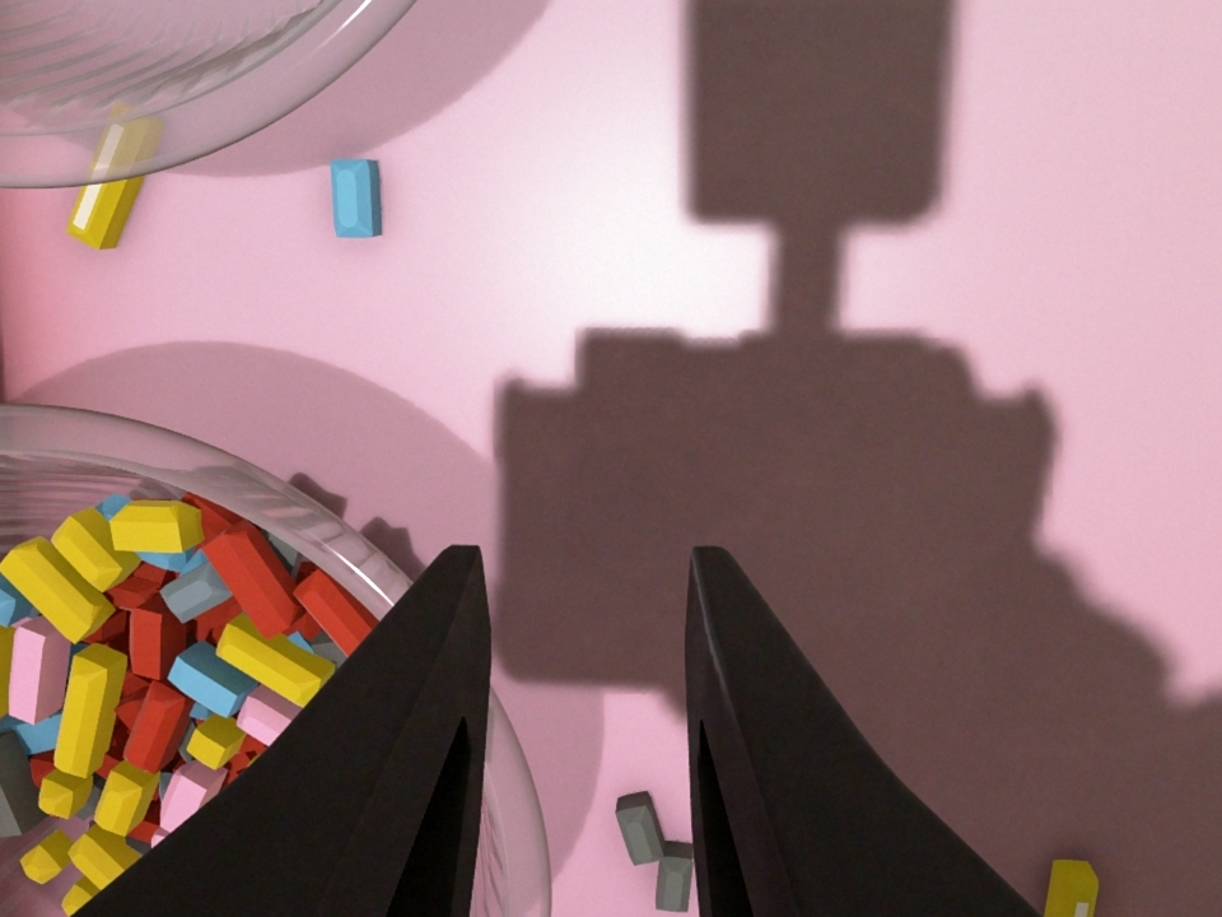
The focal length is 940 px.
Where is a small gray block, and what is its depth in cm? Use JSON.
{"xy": [670, 884], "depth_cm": 21.4}
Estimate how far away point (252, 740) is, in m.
0.199
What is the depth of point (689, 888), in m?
0.216
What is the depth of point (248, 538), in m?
0.180
